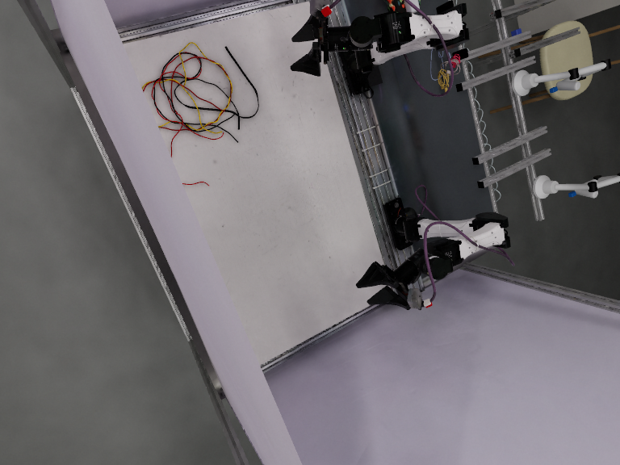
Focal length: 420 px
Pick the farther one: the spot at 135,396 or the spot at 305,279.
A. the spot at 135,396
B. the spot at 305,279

A

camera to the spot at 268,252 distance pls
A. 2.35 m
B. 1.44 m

B

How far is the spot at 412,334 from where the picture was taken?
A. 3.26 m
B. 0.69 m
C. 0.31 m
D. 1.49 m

D

